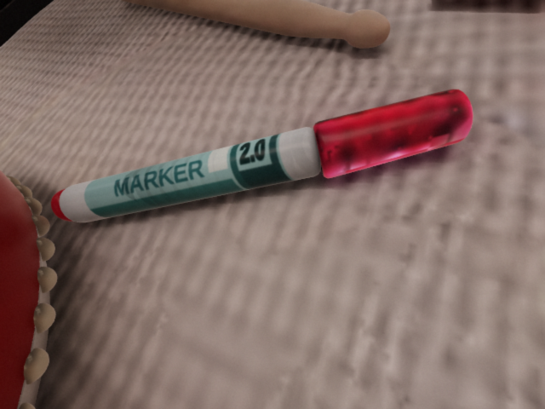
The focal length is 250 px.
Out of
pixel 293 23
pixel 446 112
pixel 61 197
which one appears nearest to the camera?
pixel 446 112

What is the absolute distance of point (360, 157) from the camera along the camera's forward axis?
0.073 m

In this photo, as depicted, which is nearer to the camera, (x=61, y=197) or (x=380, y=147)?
(x=380, y=147)

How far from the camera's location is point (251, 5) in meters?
0.127

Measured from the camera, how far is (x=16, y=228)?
7.9 cm

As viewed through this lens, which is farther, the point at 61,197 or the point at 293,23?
the point at 293,23

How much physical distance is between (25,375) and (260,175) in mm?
85

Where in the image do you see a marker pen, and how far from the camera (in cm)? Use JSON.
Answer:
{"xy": [240, 158], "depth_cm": 8.0}

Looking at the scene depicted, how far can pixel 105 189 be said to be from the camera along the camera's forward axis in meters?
0.091

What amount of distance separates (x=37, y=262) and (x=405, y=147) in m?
0.124

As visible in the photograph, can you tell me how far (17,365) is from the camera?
65 millimetres

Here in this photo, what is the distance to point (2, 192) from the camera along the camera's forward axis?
0.270ft

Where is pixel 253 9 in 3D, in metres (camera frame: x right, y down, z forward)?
(-0.010, -0.100, 0.127)

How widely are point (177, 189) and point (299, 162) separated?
4.3cm

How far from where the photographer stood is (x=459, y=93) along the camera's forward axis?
0.068m

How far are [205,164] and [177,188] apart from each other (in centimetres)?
1.3

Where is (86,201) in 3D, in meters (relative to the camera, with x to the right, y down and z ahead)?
(-0.070, -0.001, 0.092)

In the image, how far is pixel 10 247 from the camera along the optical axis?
0.239 ft
